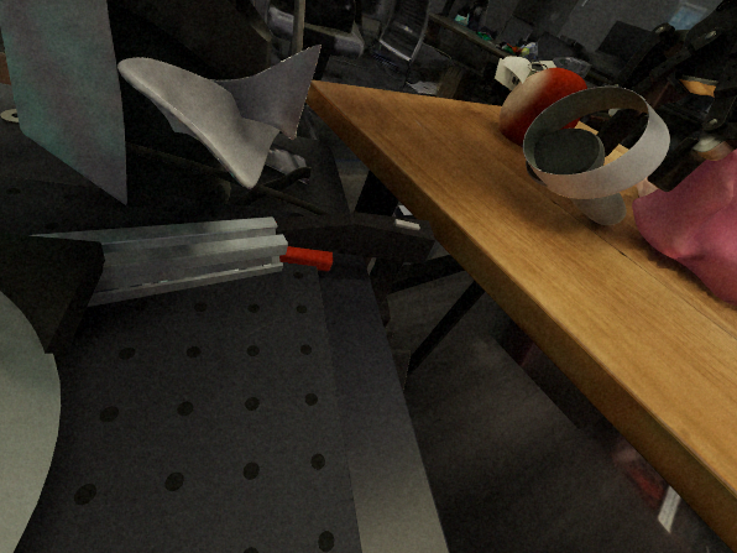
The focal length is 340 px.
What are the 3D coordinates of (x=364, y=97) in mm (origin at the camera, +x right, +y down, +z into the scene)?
(-5, -191, 352)

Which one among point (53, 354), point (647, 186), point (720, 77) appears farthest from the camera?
point (647, 186)

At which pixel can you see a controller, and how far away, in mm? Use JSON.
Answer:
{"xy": [553, 151], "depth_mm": 263}

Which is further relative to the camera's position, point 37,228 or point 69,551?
point 37,228

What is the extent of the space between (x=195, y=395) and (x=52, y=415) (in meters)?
0.051

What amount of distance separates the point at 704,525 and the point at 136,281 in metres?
1.788

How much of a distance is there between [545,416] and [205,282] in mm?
1418

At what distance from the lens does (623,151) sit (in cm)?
59.3

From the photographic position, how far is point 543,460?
3.834 ft

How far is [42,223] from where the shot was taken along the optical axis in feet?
0.574

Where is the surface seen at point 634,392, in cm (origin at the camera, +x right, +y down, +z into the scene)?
(12.8, 5.5, 17.3)

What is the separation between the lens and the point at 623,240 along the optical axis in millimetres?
305

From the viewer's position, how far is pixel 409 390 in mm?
1177

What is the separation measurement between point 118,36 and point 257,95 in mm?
79

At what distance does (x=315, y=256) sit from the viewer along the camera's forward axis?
0.702 feet

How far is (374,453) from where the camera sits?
16.9cm

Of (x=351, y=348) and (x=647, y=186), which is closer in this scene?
(x=351, y=348)

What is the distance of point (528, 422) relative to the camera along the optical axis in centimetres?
125.1
